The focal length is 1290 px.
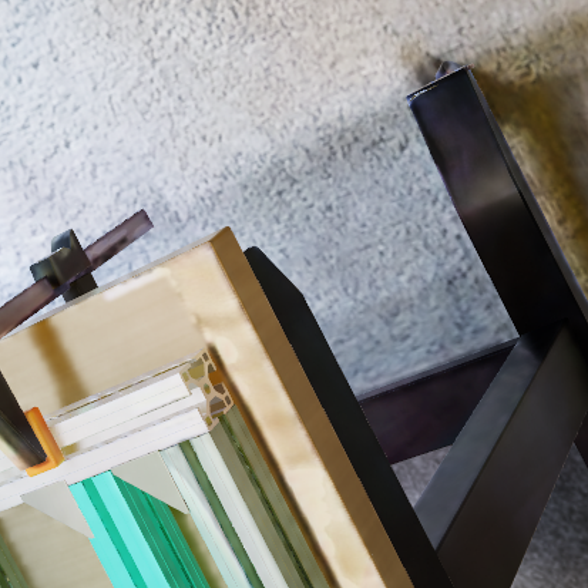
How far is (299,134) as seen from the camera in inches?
56.80

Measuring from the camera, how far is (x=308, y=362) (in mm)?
775

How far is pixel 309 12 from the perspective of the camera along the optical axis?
139.1cm

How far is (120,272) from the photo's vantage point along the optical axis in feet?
5.224

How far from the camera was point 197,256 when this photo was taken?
72.1 centimetres

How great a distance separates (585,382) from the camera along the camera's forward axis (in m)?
1.258

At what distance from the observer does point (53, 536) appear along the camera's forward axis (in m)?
0.824

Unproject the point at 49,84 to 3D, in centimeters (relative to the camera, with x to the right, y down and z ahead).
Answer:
(-29.7, -25.4, 154.5)

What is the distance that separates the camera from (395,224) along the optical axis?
1.435 metres

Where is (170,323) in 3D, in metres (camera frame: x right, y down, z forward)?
(-0.071, 0.016, 0.742)

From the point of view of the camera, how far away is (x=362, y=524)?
0.745 metres
